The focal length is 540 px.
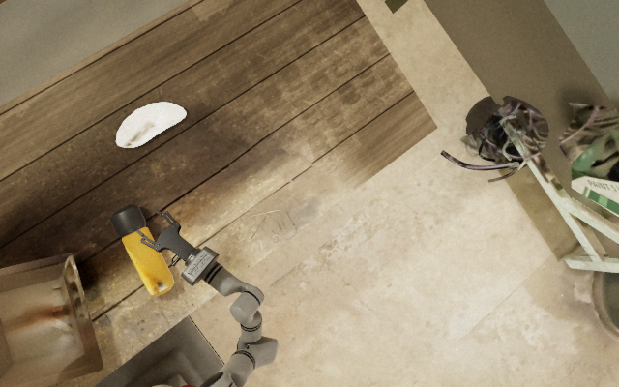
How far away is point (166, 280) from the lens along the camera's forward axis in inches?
61.26

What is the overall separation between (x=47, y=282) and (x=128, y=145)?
0.45 m

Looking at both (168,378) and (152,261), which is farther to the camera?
(168,378)

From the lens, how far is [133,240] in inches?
60.35

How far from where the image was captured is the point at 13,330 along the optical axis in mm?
1499

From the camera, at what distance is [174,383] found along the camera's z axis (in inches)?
79.37

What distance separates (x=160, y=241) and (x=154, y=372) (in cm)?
95.5

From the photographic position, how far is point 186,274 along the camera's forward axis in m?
1.28

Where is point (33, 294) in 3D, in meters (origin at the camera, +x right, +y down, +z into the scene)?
(-0.779, 0.285, 1.519)

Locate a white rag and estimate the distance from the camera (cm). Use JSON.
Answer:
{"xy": [137, 124], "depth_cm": 160.6}

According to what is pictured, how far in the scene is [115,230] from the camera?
60.94 inches

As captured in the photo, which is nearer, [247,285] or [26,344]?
[247,285]

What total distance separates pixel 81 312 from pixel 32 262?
0.609ft

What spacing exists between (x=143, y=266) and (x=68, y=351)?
0.32 meters

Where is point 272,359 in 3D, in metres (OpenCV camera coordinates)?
(-0.102, 0.456, 1.482)

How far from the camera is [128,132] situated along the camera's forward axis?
1593mm

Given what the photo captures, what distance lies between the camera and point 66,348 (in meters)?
1.53

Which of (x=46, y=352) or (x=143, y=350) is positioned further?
(x=143, y=350)
